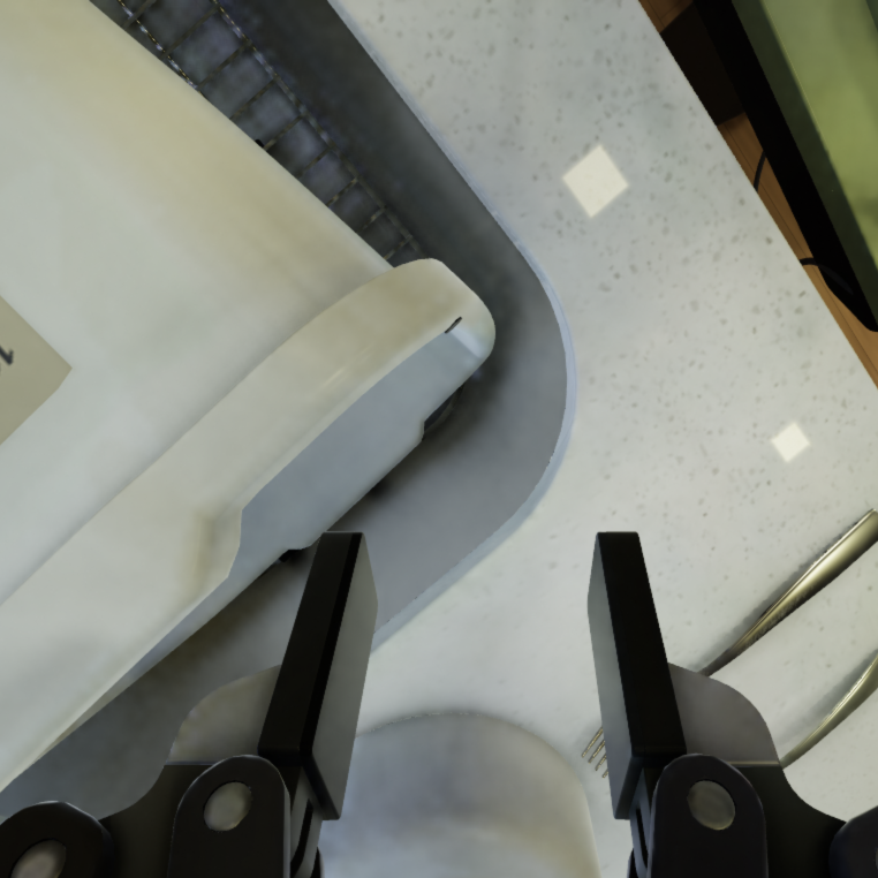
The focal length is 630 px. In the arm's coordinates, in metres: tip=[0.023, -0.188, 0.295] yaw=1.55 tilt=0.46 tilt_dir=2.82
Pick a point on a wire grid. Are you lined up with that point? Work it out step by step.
Wire grid: pixel (418, 250)
Spot straight below the gripper: (422, 346)
Gap right in the picture ≈ 0.000 m
Gap up in the picture ≈ 0.071 m
Picture right, in the arm's axes = (cos(yaw), sin(yaw)) = (cos(1.55), sin(1.55)) = (0.021, 1.000)
Picture up, in the arm's axes = (-sin(yaw), cos(yaw)) = (-1.000, 0.021)
Move = gap right × picture right + gap up × picture up = 0.000 × (0.021, 1.000) + 0.071 × (-1.000, 0.021) = (-0.071, 0.001) m
New position = tip + move = (0.023, -0.188) + (-0.071, 0.001) = (-0.048, -0.187) m
Distance to move = √((-0.071)² + 0.001²) = 0.071 m
Lined up (within 0.02 m)? 0.071 ≥ 0.02, so no
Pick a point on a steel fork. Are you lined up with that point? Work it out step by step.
Steel fork: pixel (855, 545)
Spot straight below the gripper: (422, 346)
Gap right in the picture ≈ 0.223 m
Gap up in the picture ≈ -0.089 m
Picture right, in the arm's axes = (cos(yaw), sin(yaw)) = (cos(1.55), sin(1.55)) = (0.021, 1.000)
Picture up, in the arm's axes = (-sin(yaw), cos(yaw)) = (-1.000, 0.021)
Move = gap right × picture right + gap up × picture up = 0.223 × (0.021, 1.000) + (-0.089) × (-1.000, 0.021) = (0.094, 0.221) m
New position = tip + move = (0.023, -0.188) + (0.094, 0.221) = (0.117, 0.033) m
Distance to move = √(0.094² + 0.221²) = 0.240 m
Lined up (within 0.02 m)? 0.240 ≥ 0.02, so no
